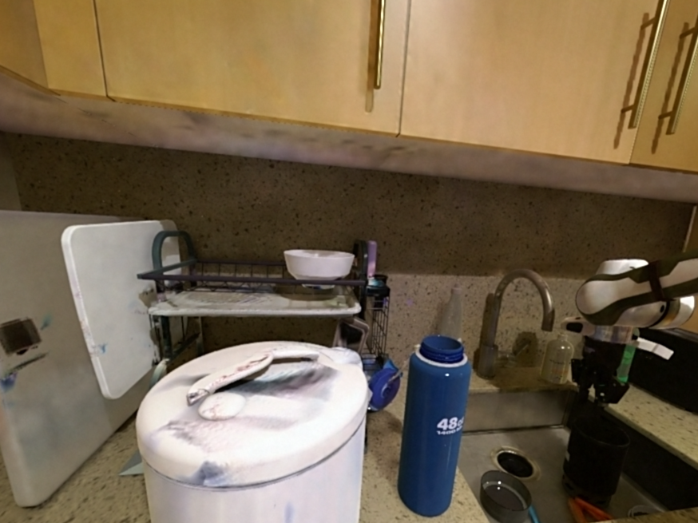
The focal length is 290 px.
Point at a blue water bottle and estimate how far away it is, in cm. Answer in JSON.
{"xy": [435, 372], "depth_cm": 39.5}
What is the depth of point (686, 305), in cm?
50.2
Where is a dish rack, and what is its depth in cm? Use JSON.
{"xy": [319, 305], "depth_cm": 64.2}
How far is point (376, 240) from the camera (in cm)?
80.7
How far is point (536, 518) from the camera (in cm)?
61.5
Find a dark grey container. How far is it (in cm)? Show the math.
Position in the image: (512, 504)
Endpoints: (496, 520), (511, 475)
Size in the image = √((511 − 496)² + (520 − 475)²) = 47 px
Real size ≈ 11.0 cm
Distance = focal length × real size ÷ size in the image = 290 × 11.0 ÷ 47 = 67.9 cm
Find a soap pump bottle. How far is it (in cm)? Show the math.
Position in the image: (557, 358)
Endpoints: (552, 382), (561, 341)
Size in the image = √((561 − 552)² + (382 − 341)²) = 42 px
Real size ≈ 13.5 cm
Distance = focal length × real size ÷ size in the image = 290 × 13.5 ÷ 42 = 93.2 cm
